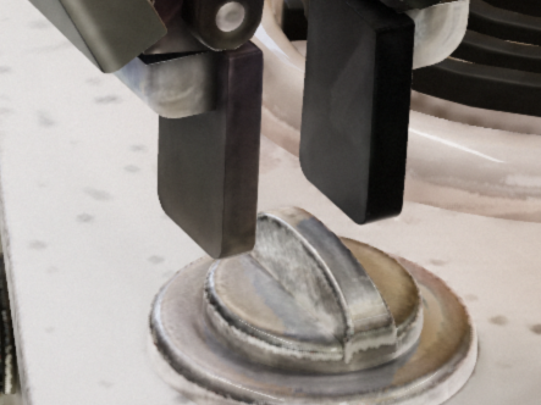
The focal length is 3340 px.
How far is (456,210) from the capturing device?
587 millimetres

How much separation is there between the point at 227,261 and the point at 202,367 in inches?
0.96

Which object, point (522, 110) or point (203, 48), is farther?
point (522, 110)

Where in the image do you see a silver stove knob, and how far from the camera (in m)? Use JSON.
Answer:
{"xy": [268, 304], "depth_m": 0.536}

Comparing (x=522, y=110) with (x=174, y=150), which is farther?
(x=522, y=110)

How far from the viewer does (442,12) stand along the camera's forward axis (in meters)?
0.523

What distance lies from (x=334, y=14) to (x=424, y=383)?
2.37 inches

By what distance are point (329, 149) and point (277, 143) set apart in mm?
73

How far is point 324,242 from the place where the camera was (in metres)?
0.535

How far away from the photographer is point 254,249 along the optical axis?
54.7 centimetres

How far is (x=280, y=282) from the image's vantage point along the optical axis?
1.775 ft

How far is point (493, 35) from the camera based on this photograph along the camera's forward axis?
61.6 cm

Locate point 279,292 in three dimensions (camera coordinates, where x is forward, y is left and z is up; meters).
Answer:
(0.539, -0.001, -0.014)

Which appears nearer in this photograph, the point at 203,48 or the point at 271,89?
the point at 203,48

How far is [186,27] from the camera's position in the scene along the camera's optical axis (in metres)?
0.500

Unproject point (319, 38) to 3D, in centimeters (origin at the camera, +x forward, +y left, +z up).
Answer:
(53.2, -0.8, 2.6)

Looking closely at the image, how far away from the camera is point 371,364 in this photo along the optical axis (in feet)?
1.738

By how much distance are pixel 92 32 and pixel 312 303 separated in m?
0.074
